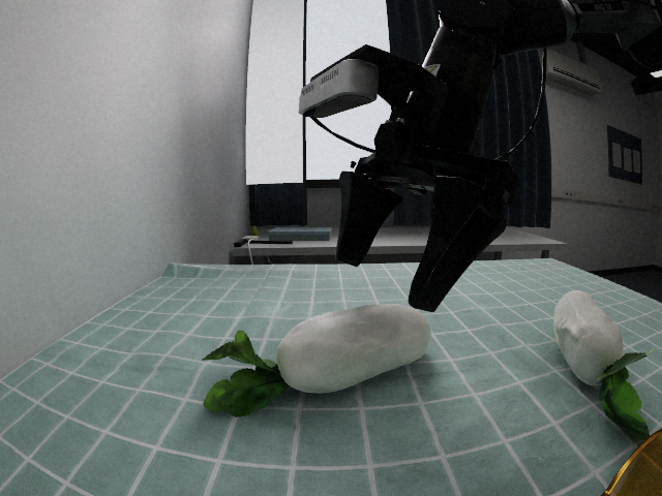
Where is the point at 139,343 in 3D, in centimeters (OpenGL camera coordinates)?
(-18.2, -9.1, -22.8)

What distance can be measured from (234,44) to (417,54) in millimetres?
660

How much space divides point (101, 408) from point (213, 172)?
2.199 ft

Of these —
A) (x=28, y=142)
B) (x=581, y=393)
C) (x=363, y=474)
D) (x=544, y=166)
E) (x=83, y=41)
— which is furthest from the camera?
(x=544, y=166)

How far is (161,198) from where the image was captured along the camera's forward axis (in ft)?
1.524

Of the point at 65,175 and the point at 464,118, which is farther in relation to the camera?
the point at 65,175

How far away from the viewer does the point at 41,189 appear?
197mm

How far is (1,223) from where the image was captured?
145mm

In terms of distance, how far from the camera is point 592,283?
13.98 inches

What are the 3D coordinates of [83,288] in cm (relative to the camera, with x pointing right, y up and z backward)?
(-30.1, -5.0, -26.6)

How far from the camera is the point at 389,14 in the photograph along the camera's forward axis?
898 millimetres

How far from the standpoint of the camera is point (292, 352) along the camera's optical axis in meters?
0.169

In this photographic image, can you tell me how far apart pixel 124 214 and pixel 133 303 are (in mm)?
134

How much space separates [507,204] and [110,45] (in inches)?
19.23

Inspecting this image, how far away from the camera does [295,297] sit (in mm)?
368

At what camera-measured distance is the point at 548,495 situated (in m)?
0.076

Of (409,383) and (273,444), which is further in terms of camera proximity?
(409,383)
